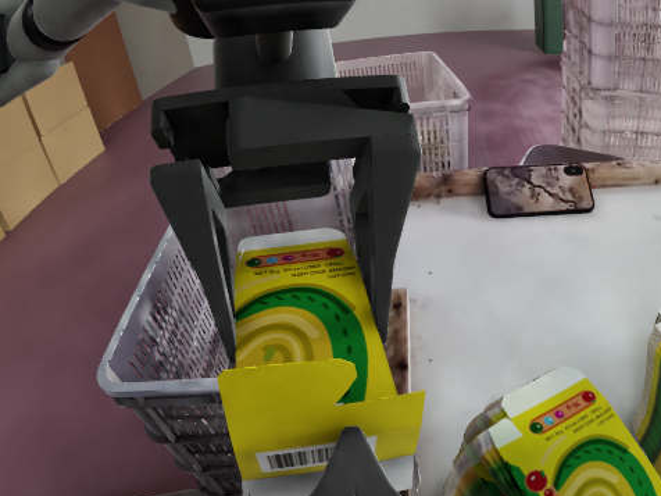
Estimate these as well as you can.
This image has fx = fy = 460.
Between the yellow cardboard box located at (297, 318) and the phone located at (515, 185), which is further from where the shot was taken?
the phone
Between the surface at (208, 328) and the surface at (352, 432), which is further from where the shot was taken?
the surface at (208, 328)
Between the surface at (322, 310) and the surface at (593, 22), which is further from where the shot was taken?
the surface at (593, 22)
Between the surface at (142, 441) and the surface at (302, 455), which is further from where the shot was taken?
the surface at (142, 441)
